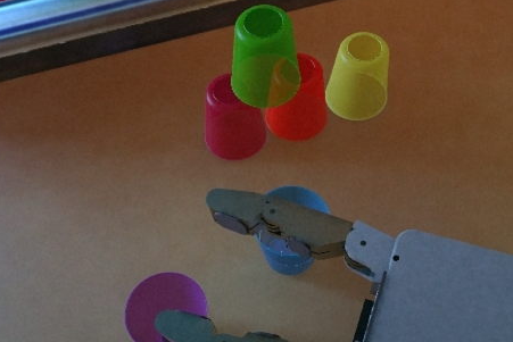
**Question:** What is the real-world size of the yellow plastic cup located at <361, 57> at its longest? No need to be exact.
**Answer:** 10 centimetres

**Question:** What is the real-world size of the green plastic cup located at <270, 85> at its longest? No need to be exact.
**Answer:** 10 centimetres

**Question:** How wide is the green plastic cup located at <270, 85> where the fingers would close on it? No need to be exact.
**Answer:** 7 centimetres

